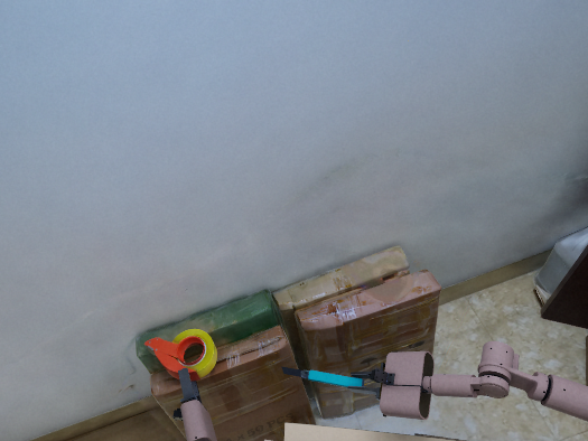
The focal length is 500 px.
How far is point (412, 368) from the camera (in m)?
1.13
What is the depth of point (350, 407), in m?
1.84
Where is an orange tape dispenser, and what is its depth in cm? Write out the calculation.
Location: (165, 348)
Opposite edges: (165, 368), (204, 332)
Size in the image = sqrt((204 - 165)^2 + (368 - 332)^2) = 53 px
Physical size: about 14.2 cm
Distance from the camera = focal length * physical size / size in the image = 500 * 14.2 / 53 = 134.0 cm
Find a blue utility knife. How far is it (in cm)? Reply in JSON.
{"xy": [320, 378], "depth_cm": 126.7}
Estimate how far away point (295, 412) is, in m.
1.66
